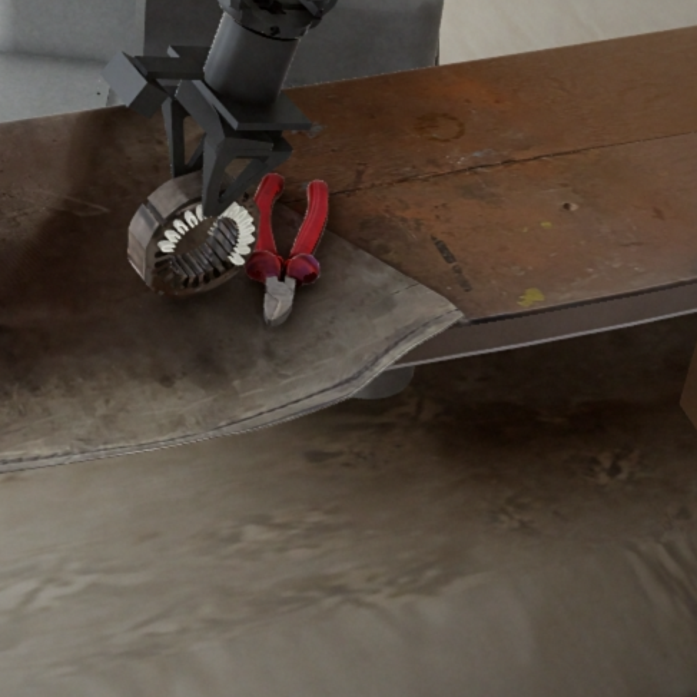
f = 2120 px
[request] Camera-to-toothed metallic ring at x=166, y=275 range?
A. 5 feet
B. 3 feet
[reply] A.
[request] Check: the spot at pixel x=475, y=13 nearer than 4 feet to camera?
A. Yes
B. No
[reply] B.
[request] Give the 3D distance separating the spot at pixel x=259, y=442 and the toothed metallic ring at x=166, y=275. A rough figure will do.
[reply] 2 feet
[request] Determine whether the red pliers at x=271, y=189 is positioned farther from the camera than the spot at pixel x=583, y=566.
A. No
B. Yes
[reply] A.
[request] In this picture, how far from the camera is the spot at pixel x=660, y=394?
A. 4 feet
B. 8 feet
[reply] B.
